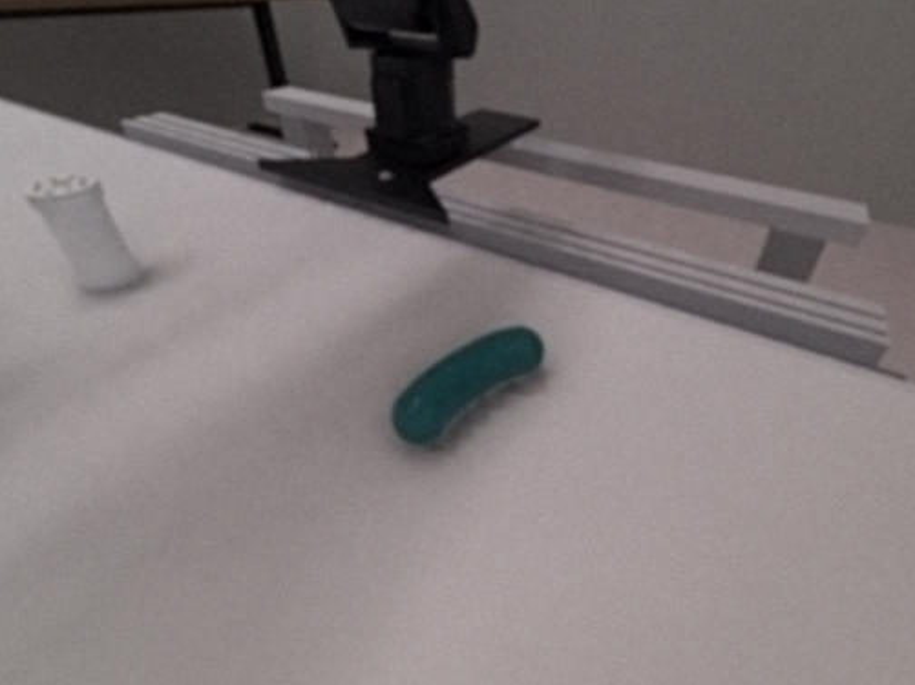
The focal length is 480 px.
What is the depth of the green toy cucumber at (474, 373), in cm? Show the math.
Actual size ≈ 7.1 cm
Edges: (394, 431), (534, 331)
Size in pixels = √((534 - 394)² + (431 - 331)²) = 172 px
Distance from the camera = focal length · actual size / size in pixels = 480 · 7.1 / 172 = 19.8 cm
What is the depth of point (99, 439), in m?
0.180
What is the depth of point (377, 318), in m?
0.248
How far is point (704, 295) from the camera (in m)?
0.265
